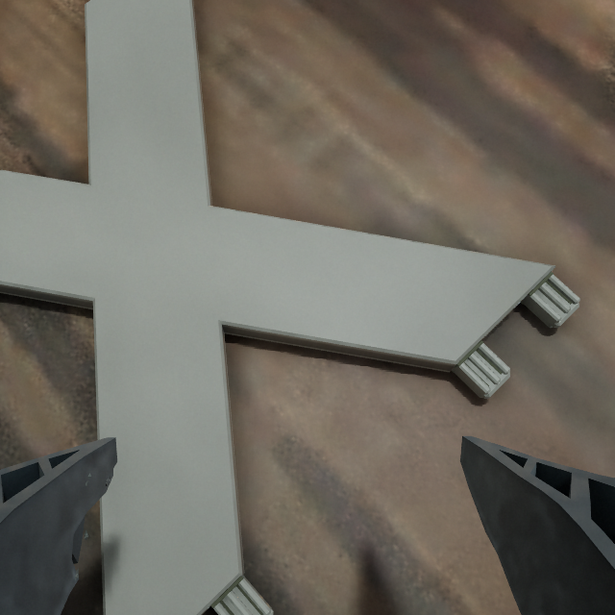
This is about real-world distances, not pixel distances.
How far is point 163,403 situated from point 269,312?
0.112 feet

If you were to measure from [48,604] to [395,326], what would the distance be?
4.44 inches

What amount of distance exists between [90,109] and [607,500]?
0.168m

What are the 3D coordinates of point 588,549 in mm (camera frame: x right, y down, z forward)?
(29, 25, 74)

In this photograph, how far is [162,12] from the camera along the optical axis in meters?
0.212

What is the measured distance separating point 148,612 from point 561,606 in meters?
0.108

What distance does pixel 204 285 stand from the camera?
18.5cm

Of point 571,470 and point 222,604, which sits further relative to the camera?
point 222,604

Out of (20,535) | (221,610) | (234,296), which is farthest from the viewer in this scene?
(234,296)

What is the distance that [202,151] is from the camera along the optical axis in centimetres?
19.8

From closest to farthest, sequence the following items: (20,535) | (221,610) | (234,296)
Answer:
(20,535) → (221,610) → (234,296)

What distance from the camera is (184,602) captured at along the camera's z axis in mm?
161

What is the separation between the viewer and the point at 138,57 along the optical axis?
0.207 m

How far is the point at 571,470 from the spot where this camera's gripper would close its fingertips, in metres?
0.044

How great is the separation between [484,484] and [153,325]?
10.1cm

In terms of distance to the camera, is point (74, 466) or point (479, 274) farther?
point (479, 274)

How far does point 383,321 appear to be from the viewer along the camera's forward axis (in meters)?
0.183

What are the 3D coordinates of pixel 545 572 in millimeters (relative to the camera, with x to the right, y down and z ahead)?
(28, 31, 85)

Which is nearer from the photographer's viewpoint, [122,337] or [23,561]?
[23,561]

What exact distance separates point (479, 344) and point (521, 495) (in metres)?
0.093

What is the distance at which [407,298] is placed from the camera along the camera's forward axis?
0.185 m

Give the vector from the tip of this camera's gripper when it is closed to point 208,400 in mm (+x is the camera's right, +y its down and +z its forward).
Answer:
(-21, -1, 58)

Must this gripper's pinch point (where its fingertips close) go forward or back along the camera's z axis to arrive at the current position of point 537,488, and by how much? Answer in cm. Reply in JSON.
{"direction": "back", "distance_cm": 3.1}

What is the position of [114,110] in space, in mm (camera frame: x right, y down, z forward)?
(-53, -55, 201)

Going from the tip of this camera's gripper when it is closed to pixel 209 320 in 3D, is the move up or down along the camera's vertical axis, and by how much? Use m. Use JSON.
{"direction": "up", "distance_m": 0.020}

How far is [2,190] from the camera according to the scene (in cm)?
19.3

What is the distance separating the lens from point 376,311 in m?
0.184
